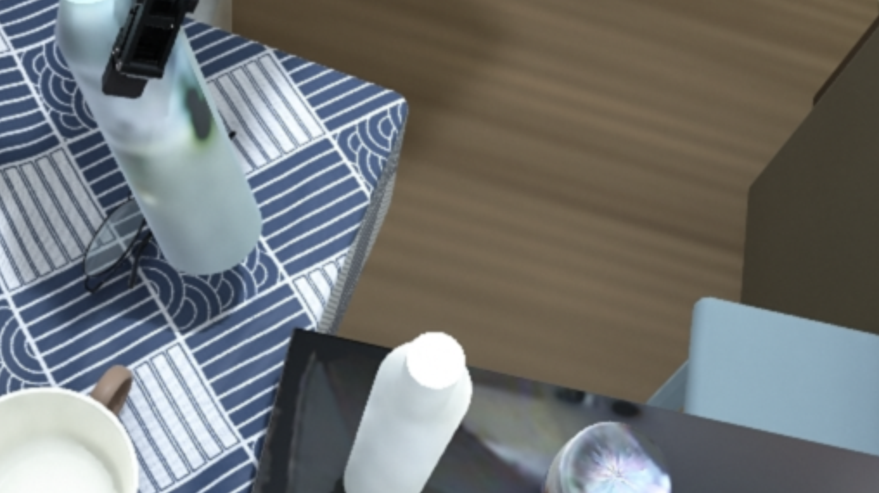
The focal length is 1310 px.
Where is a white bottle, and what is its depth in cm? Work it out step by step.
Location: (405, 441)
Edge pixels: (367, 405), (446, 445)
Size in pixels = sqrt((446 - 367)^2 + (445 - 405)^2) = 89 px
True size ≈ 4.0 cm
Distance = focal length * true size / size in pixels = 1310 * 4.0 / 89 = 58.9 cm
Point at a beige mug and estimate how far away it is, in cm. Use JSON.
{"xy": [38, 476], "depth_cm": 74.5}
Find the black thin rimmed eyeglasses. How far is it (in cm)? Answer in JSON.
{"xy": [113, 246], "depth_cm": 78.7}
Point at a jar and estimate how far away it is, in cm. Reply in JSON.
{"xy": [622, 485], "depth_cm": 67.8}
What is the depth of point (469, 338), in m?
1.629
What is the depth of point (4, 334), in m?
0.781
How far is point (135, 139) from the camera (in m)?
0.635
